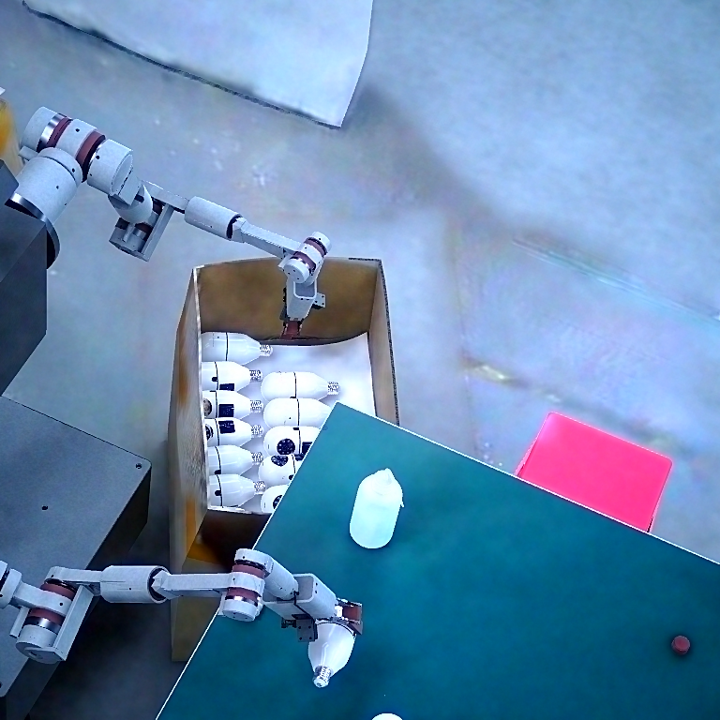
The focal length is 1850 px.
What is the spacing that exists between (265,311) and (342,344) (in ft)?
0.581

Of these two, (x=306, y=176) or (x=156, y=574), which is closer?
(x=156, y=574)

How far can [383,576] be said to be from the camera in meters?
3.038

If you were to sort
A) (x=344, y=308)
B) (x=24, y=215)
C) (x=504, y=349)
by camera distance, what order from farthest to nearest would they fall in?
(x=504, y=349) > (x=344, y=308) > (x=24, y=215)

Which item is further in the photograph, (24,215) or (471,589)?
(471,589)

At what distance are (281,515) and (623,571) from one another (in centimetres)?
58.3

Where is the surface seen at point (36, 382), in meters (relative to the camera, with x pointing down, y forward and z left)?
(0.048, 4.041, 0.708)

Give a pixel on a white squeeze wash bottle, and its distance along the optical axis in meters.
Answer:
[373, 515], 2.985 meters

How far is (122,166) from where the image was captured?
3.039m

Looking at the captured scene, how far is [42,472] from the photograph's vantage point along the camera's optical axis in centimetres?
343.1

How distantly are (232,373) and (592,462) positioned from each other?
28.63 inches

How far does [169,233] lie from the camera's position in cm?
435.9

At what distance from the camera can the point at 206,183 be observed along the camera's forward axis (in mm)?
4476

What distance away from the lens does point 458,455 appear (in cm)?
321.2

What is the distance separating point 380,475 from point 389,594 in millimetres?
206

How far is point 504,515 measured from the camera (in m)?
3.146

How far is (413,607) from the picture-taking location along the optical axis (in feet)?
9.870

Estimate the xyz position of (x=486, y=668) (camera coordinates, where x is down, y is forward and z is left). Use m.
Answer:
(0.494, 2.956, -0.202)
